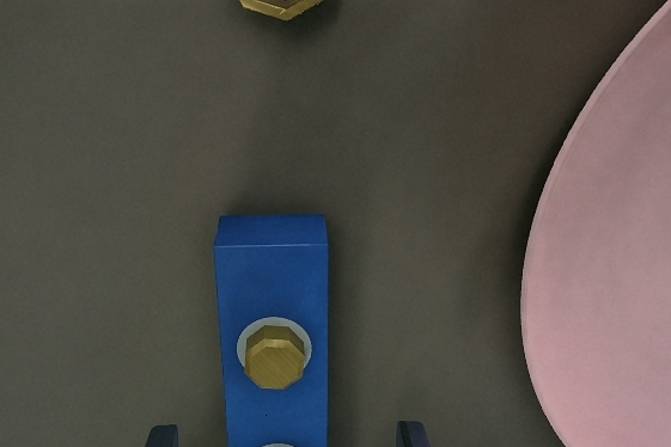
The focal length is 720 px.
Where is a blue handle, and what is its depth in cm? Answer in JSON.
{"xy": [278, 287], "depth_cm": 19.2}
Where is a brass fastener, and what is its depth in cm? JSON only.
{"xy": [264, 362], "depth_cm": 19.3}
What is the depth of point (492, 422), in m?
0.24
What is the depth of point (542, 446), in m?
0.25
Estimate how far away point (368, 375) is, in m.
0.23
